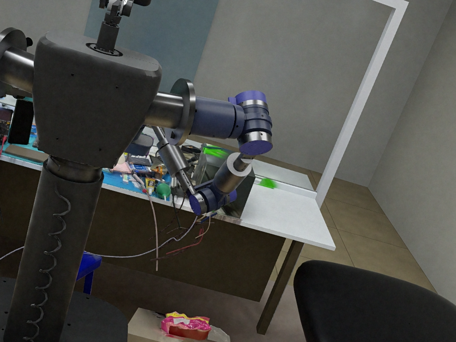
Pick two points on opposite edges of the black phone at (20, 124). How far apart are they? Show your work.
True span ≈ 16.8 cm
Opposite edges: (17, 144), (26, 100)
Apparent span = √((26 - 17)² + (144 - 100)²) = 45 px
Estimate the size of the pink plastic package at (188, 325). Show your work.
True span ≈ 18.8 cm
Opposite edges: (162, 320), (210, 330)
Apparent span = √((210 - 162)² + (330 - 320)²) = 49 px
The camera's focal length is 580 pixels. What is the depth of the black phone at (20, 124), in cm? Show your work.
Depth = focal length × true span / apparent span = 580 × 16.8 / 45 = 216.5 cm
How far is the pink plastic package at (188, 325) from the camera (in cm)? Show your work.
Depth = focal length × true span / apparent span = 580 × 18.8 / 49 = 222.5 cm
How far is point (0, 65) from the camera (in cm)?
136.6
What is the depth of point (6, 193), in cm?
279.4
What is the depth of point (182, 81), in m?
1.485
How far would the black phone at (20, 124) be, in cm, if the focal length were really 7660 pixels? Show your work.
Depth = focal length × true span / apparent span = 7660 × 16.8 / 45 = 2859.7 cm
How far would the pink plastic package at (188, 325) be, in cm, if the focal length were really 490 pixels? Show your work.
Depth = focal length × true span / apparent span = 490 × 18.8 / 49 = 188.0 cm
